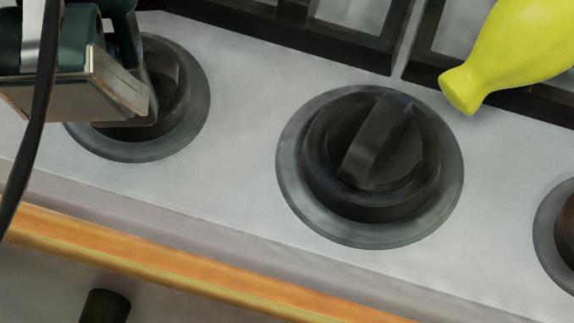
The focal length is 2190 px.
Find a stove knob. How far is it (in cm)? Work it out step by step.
Pixel: (390, 148)
Endpoints: (301, 162), (441, 153)
Size in pixels = √((441 − 301)² + (162 − 153)²) = 140 px
Real size ≈ 4.4 cm
Distance = focal length × real size / size in pixels = 2190 × 4.4 / 140 = 68.8 cm
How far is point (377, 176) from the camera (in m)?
0.683
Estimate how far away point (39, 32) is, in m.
0.574
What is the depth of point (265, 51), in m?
0.722
